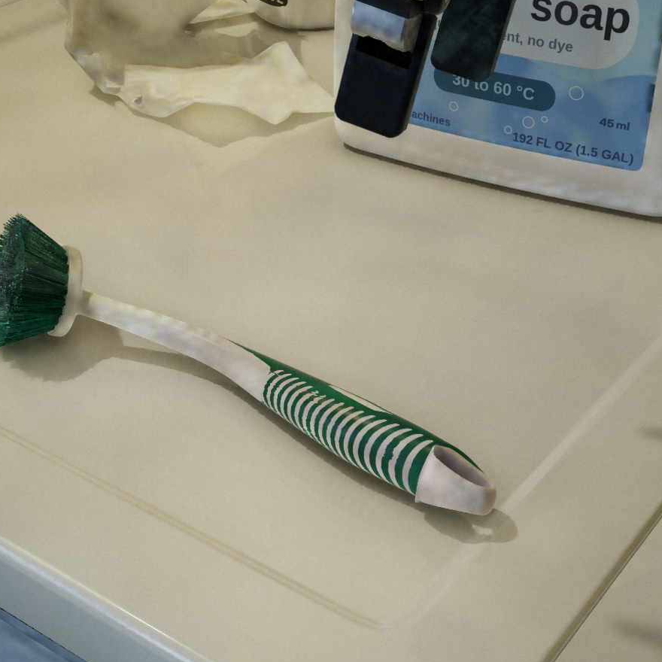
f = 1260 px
Query: Depth estimate for the crumpled paper towel at (x=153, y=76), please. (Unit: millimeters)
Result: about 791 mm
Query: Depth estimate for point (x=579, y=509), please. (Unit: millimeters)
Result: about 455 mm
Query: Depth estimate for point (x=93, y=280), please. (Unit: millimeters)
Result: about 594 mm
Query: Depth estimate for point (x=344, y=450), please. (Unit: millimeters)
Result: about 467 mm
Query: Depth estimate for point (x=126, y=398), please. (Unit: millimeters)
Result: about 515 mm
